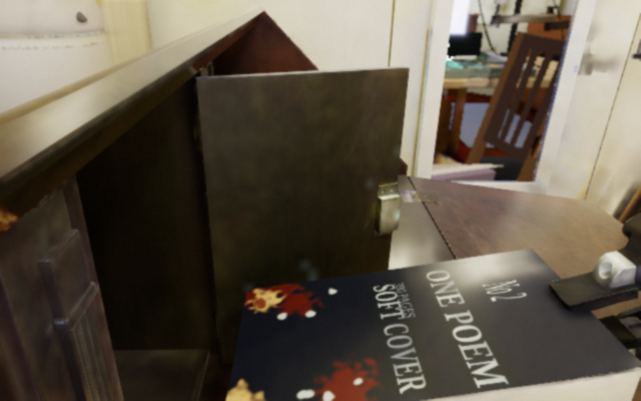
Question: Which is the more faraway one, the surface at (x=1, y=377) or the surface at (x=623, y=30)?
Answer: the surface at (x=623, y=30)

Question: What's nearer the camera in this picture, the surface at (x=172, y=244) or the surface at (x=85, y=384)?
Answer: the surface at (x=85, y=384)

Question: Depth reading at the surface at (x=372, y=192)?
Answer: 350 mm

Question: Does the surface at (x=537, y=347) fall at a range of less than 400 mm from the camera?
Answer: yes

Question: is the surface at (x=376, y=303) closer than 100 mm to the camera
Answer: no

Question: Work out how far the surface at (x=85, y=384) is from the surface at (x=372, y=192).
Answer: 253 mm

